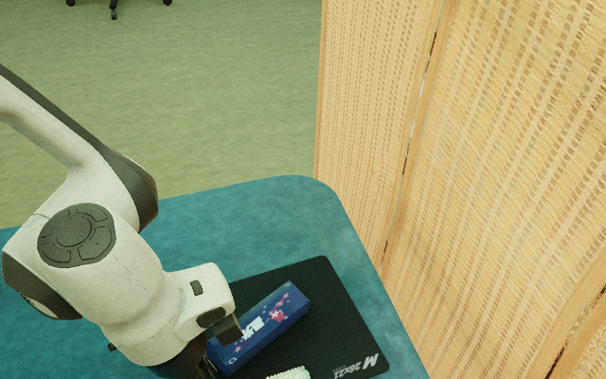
What is the distance between the camera and the dark blue box at x=257, y=319? Measure in mm.
Answer: 864
Could you estimate how far the surface at x=12, y=121 is from the camera? Measure in mm.
Answer: 566
depth of the surface at x=415, y=323
Measure in mm.
Answer: 1186
Tell me the distance between the camera and the surface at x=421, y=155. Measure in mm.
Answer: 1034
How much is the distance from the surface at x=421, y=155 to the surface at x=352, y=61? Measure in mm.
Answer: 362
